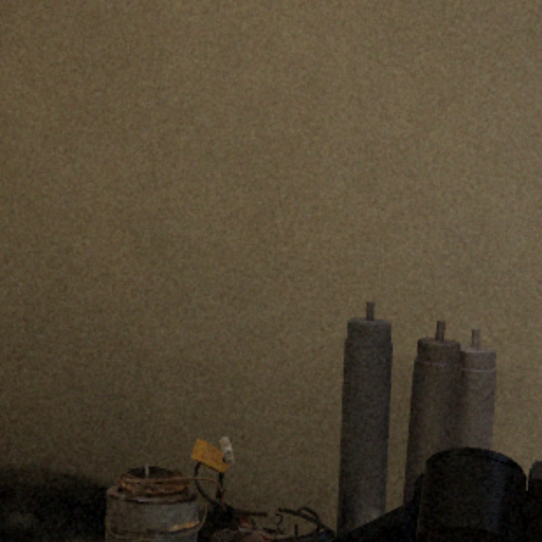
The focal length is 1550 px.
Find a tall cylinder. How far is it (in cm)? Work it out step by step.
Location: (356, 416)
Edges: (342, 417), (389, 419)
Span in pixels = sqrt((389 - 342)**2 + (419 - 417)**2) = 47 px
Actual span ~ 8.9 cm
Distance = focal length * actual span / span in pixels = 1550 * 8.9 / 47 = 293.5 cm
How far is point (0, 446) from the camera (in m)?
3.456
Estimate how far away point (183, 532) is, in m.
2.789
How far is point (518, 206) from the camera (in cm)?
326.0
